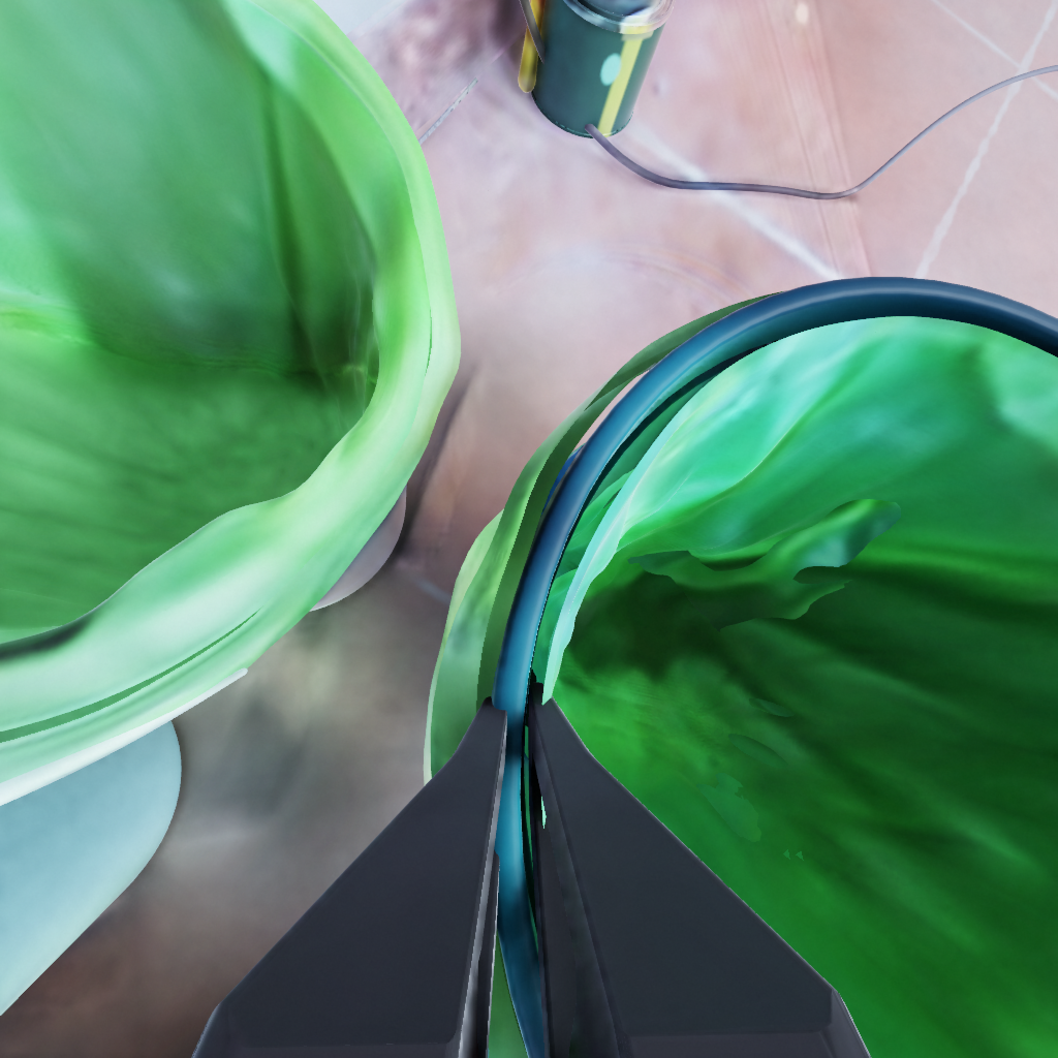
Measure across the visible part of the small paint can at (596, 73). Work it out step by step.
True span ≈ 12.4 cm
Edges: (537, 61), (643, 83)
Span in pixels = sqrt((643 - 537)^2 + (83 - 61)^2) = 108 px
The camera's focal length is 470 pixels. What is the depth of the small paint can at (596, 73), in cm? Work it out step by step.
Depth = focal length * true span / span in pixels = 470 * 12.4 / 108 = 54.0 cm
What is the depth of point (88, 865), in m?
0.259
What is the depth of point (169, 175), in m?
0.224
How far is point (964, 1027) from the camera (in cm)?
15.0
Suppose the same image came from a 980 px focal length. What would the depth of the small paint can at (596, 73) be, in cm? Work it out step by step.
Depth = focal length * true span / span in pixels = 980 * 12.4 / 108 = 112.5 cm
